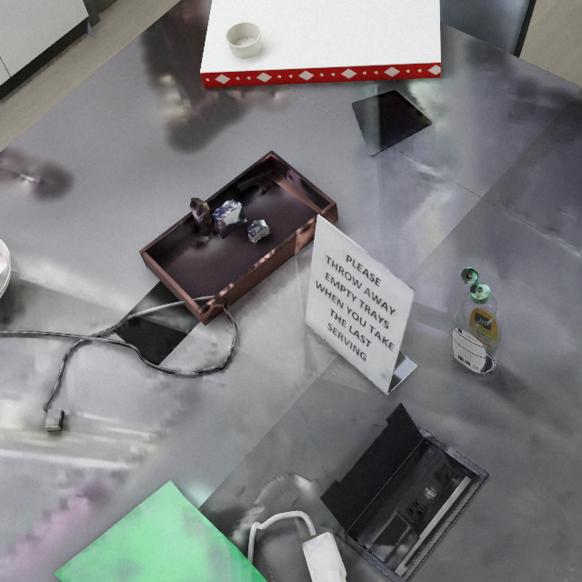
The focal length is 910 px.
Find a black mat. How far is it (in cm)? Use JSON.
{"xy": [396, 119], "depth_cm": 185.9}
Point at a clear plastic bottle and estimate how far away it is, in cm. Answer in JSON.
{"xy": [479, 347], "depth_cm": 145.6}
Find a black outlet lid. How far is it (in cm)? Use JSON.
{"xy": [385, 452], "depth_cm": 144.3}
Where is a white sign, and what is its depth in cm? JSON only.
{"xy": [348, 275], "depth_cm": 146.1}
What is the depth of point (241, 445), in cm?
152.7
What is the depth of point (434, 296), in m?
1.63
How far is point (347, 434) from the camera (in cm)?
151.2
